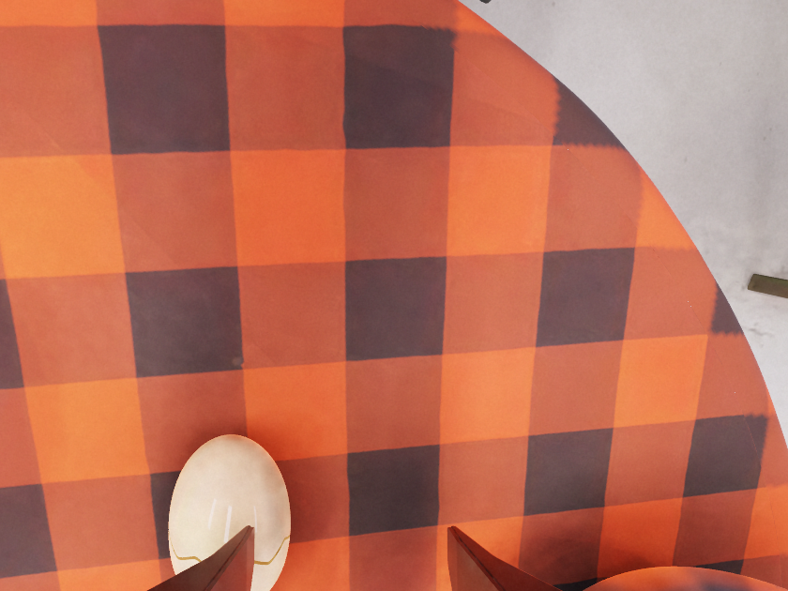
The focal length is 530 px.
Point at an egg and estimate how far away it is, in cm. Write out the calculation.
Location: (225, 471)
Edge pixels: (172, 496), (288, 498)
Apparent size = sqrt((288 - 172)^2 + (498 - 496)^2) = 116 px
True size ≈ 4.1 cm
Distance from the camera = focal length * true size / apparent size = 530 * 4.1 / 116 = 18.7 cm
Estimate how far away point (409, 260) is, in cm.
20.8
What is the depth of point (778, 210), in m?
1.046
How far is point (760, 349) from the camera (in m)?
1.119
